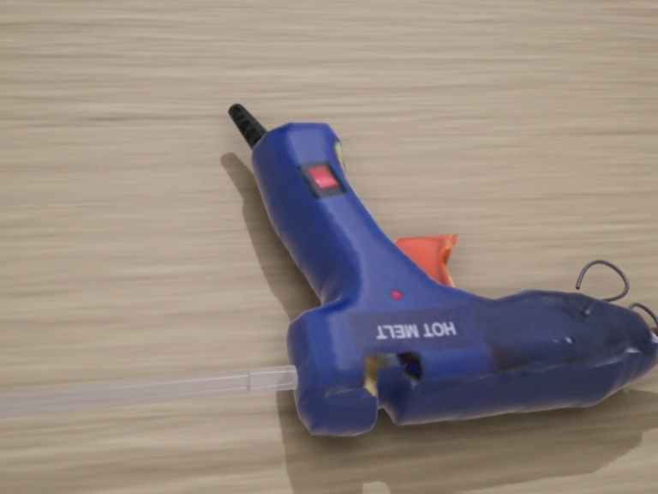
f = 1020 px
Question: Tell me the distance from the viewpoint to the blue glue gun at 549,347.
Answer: About 30.9 centimeters

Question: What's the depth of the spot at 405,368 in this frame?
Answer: About 29.9 centimeters

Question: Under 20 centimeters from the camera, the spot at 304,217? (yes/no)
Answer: No

